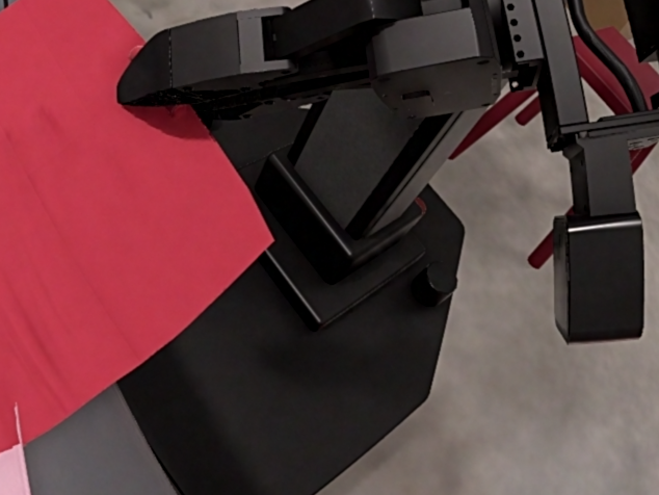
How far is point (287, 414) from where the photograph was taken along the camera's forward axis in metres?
0.67

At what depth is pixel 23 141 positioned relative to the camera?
0.24 meters

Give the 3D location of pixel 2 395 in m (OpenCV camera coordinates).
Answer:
(-0.130, 0.065, 0.198)

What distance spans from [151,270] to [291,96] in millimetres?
99

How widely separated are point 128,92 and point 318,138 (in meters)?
0.42

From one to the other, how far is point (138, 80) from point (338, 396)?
550 millimetres

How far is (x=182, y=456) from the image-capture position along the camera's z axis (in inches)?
23.57

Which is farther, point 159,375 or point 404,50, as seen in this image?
point 159,375

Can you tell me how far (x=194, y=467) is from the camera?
0.60 metres

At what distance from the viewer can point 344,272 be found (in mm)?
714

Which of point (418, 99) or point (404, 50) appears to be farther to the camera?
point (418, 99)

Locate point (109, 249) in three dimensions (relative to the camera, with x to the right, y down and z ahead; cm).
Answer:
(-9.5, 0.3, 23.1)

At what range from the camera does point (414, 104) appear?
218mm

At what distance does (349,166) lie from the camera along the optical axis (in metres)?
0.63

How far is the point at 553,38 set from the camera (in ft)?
0.59

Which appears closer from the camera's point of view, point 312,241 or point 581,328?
point 581,328

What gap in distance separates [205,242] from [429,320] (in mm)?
611
